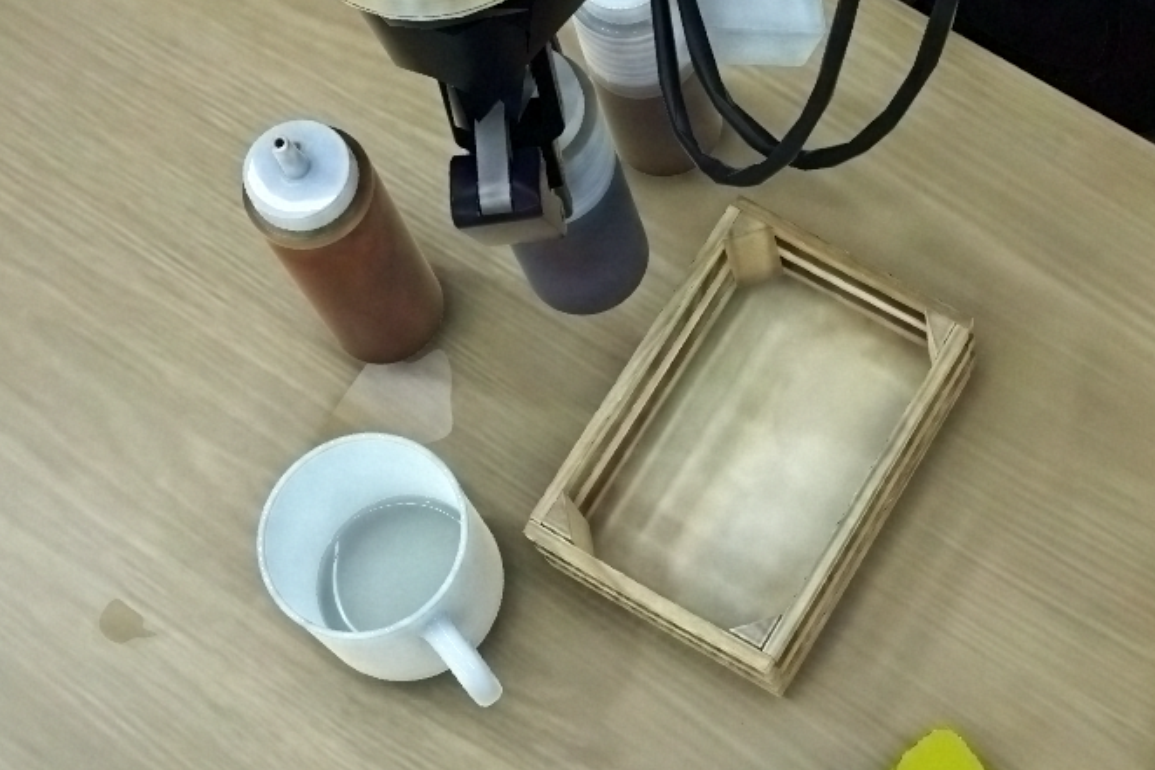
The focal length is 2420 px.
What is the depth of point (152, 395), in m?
1.01
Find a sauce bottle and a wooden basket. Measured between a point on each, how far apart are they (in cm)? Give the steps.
Sauce bottle: at (388, 283), depth ≈ 95.0 cm
Wooden basket: at (772, 517), depth ≈ 97.8 cm
Difference across the image ≈ 17.8 cm
Depth difference = 97.8 - 95.0 = 2.8 cm
Total distance = √(difference across the image² + depth difference²) = √(17.8² + 2.8²) = 18.0 cm
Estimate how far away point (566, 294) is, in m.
0.91
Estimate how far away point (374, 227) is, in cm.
91.2
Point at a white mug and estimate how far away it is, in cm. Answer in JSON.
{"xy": [355, 531], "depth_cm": 96.9}
